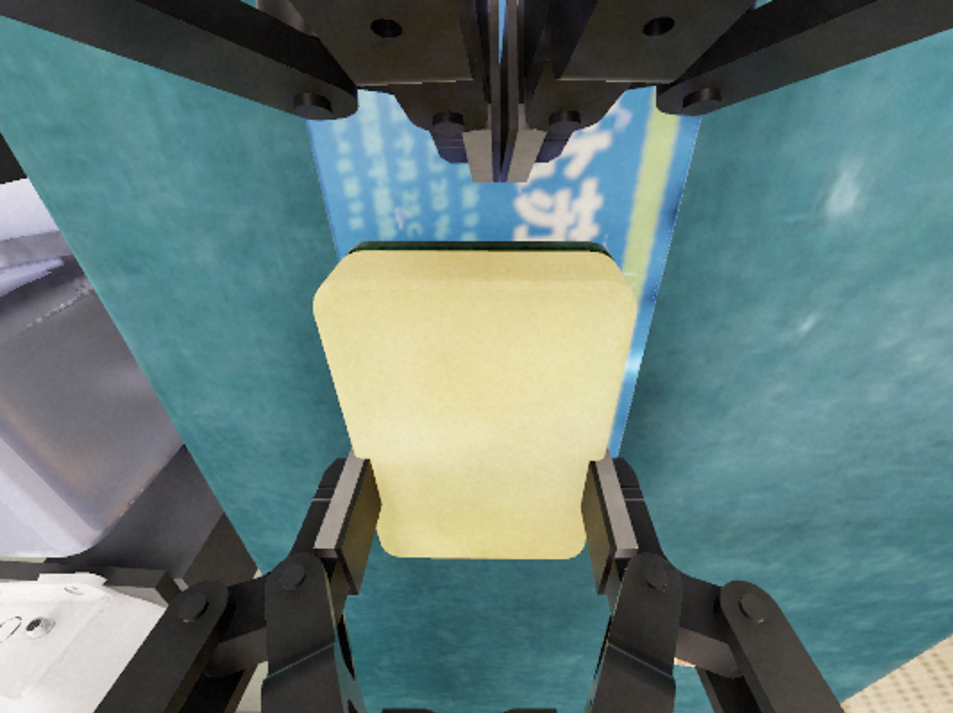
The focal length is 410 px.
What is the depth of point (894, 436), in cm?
27.0
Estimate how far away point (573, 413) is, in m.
0.108
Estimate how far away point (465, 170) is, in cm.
11.1
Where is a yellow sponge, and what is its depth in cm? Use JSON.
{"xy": [426, 361], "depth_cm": 9.9}
